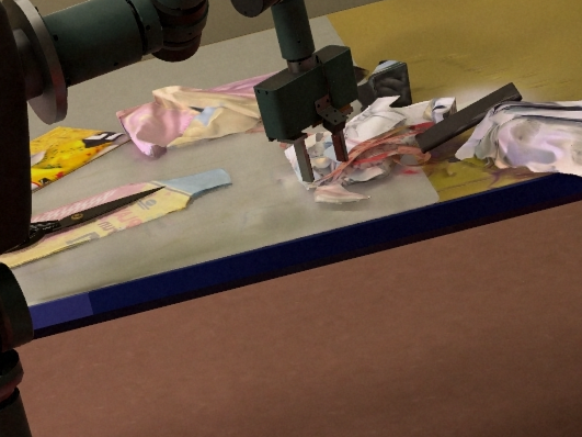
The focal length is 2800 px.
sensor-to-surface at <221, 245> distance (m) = 3.83
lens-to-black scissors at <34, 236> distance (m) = 3.96
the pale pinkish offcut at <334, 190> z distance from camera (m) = 3.89
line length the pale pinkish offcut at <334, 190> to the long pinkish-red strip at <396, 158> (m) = 0.11
